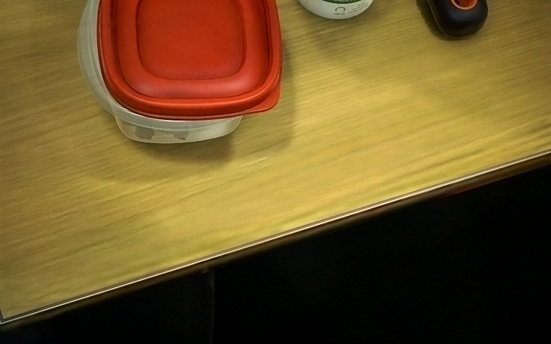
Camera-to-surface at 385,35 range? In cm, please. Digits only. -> 98.7
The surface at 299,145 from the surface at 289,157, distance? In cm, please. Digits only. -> 1.2
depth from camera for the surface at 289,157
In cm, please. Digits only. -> 93.2
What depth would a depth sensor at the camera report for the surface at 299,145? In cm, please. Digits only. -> 93.7
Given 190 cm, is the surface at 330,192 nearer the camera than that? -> Yes
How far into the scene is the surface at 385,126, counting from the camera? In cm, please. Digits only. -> 95.0
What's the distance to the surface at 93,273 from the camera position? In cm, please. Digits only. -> 87.9
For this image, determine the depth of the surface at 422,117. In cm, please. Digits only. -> 95.6
